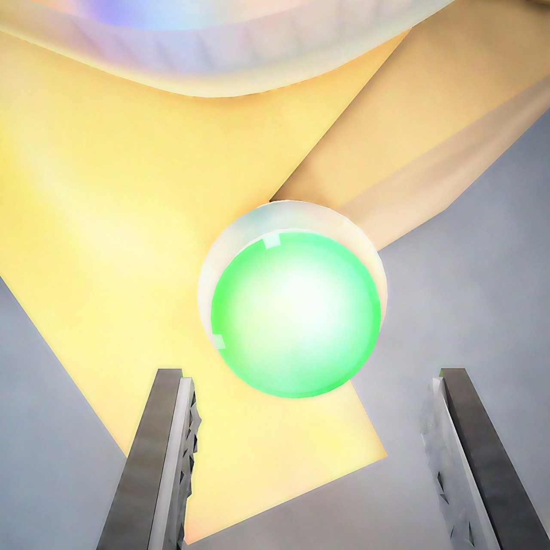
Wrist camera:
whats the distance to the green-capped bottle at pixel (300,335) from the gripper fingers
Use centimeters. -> 5.4
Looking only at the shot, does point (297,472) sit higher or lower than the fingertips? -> lower
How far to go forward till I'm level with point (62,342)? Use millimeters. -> 139
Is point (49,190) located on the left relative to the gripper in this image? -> yes
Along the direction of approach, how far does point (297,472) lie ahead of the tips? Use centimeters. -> 10.7
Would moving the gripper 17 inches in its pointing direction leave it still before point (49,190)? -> no
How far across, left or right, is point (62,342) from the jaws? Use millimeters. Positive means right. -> -121
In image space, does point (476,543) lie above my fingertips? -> no
